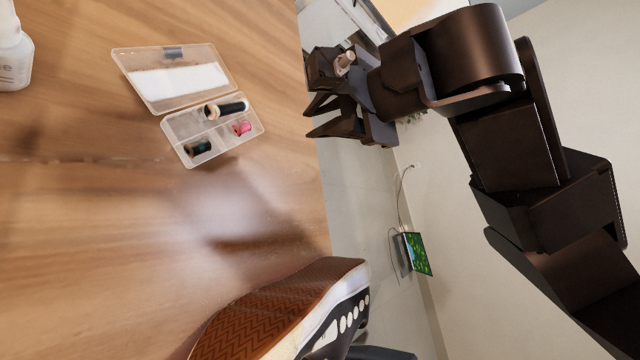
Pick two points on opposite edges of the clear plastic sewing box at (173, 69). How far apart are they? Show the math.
Real size ≈ 7.8 cm
Edges: (166, 45), (185, 106)
Size in the image = √((185 − 166)² + (106 − 45)²) = 64 px
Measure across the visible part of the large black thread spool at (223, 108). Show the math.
Real size ≈ 6.4 cm
Edges: (204, 113), (248, 102)
Size in the image = √((248 − 204)² + (113 − 102)²) = 45 px
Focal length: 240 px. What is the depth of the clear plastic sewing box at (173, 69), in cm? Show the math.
Depth = focal length × real size / size in the image = 240 × 7.8 / 64 = 29.2 cm
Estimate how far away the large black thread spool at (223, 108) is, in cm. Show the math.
Depth = focal length × real size / size in the image = 240 × 6.4 / 45 = 34.1 cm
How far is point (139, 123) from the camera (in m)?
0.249
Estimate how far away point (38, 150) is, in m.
0.188
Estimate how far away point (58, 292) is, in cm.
17.3
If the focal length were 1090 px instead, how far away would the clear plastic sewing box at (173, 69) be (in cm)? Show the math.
Depth = focal length × real size / size in the image = 1090 × 7.8 / 64 = 132.8 cm
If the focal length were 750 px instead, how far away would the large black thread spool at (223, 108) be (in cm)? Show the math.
Depth = focal length × real size / size in the image = 750 × 6.4 / 45 = 106.7 cm
